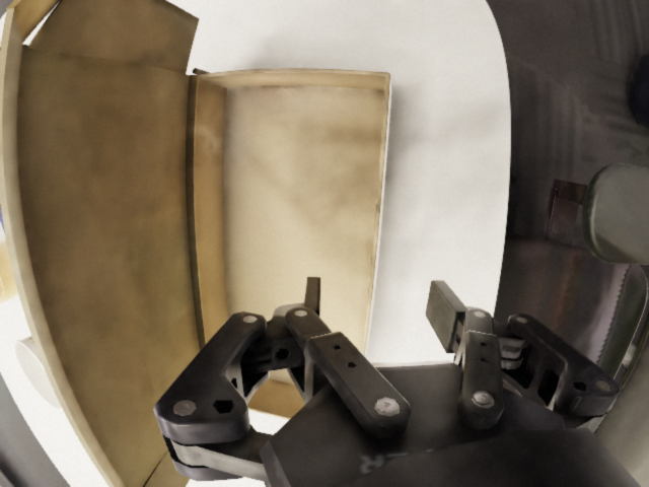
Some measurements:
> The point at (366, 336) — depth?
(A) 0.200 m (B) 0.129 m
A
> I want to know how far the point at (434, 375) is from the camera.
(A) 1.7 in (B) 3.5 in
B
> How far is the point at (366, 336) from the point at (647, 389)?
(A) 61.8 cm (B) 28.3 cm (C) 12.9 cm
A
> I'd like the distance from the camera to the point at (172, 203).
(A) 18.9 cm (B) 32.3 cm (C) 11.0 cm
A
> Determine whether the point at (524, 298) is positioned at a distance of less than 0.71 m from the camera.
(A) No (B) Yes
B
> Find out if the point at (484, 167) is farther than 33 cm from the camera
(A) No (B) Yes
A
